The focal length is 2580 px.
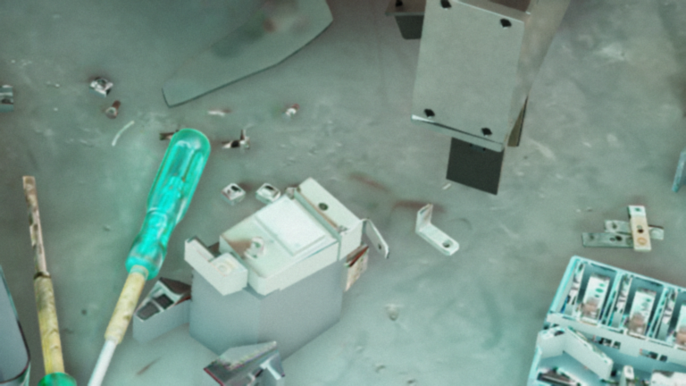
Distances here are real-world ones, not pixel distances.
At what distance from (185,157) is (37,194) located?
0.246 ft

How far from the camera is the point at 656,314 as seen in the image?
3.913ft

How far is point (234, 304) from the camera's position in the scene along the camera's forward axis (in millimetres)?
1173

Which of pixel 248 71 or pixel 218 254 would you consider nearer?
pixel 218 254

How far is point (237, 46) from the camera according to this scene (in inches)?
52.82

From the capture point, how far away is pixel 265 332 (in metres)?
1.179

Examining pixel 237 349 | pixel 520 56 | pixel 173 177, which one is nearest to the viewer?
pixel 520 56

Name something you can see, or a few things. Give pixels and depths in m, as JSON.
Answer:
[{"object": "flat metal strip", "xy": [609, 224], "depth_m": 1.279}, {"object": "green screwdriver", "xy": [178, 188], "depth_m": 1.250}]

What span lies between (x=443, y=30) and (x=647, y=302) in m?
0.183

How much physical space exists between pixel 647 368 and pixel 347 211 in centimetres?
15.7

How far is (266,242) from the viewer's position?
1.166m

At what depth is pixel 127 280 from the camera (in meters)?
1.223

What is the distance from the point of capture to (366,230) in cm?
126.4

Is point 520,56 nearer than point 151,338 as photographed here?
Yes

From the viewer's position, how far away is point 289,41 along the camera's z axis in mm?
1348

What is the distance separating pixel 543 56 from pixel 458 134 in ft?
0.207

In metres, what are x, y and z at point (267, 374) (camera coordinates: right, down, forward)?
(-0.034, 0.083, 1.170)

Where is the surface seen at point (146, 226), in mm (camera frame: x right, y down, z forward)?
(-95, 16, 1239)
